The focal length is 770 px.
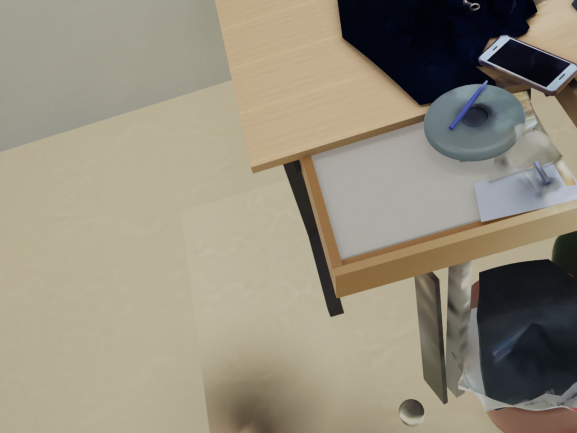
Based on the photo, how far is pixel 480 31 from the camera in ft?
4.778

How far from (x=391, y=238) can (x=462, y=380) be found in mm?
479

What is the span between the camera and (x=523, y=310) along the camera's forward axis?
1611mm

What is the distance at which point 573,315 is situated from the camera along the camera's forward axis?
1613 mm

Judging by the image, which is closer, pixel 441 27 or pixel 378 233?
pixel 378 233

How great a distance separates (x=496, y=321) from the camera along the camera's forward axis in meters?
1.612

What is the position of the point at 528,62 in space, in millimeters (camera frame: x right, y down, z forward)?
(427, -274, 1376)

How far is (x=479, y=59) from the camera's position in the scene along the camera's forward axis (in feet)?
4.617

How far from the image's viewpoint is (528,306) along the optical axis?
161.7cm

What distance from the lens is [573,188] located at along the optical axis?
4.065ft

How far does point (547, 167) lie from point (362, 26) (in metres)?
0.486

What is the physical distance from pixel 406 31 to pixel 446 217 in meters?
0.413

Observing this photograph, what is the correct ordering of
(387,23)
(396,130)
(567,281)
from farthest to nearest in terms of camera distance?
(567,281) → (387,23) → (396,130)

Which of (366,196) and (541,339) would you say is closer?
(366,196)

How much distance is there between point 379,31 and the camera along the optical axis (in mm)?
1510

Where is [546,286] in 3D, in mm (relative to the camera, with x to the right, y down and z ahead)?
(552, 149, 1657)

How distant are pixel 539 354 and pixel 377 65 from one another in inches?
26.07
